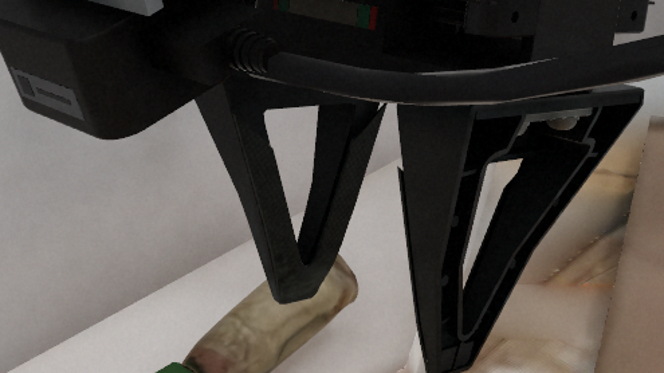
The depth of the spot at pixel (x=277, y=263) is 12.7 in.
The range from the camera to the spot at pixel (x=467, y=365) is 11.7 in.
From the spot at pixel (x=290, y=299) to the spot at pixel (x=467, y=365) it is 2.3 in.
